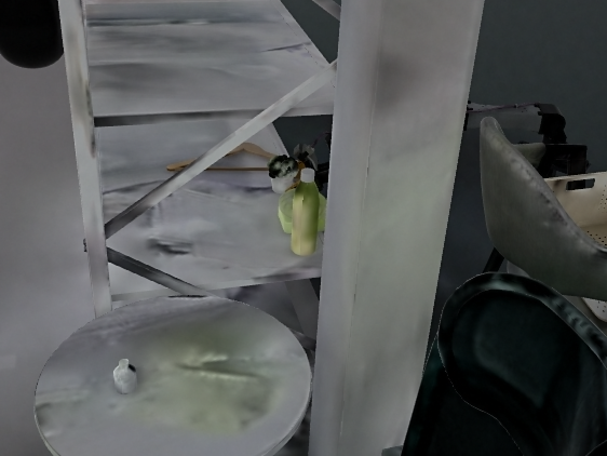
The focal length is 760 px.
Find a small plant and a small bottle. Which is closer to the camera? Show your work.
Small plant: at (283, 177), depth ≈ 211.0 cm
Small bottle: at (127, 372), depth ≈ 140.3 cm
Comparison: 140.3 < 211.0
Closer to the camera: small bottle
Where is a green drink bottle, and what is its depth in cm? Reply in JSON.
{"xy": [300, 240], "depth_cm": 185.8}
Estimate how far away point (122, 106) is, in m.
1.54
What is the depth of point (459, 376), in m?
1.03
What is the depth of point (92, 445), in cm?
131.0
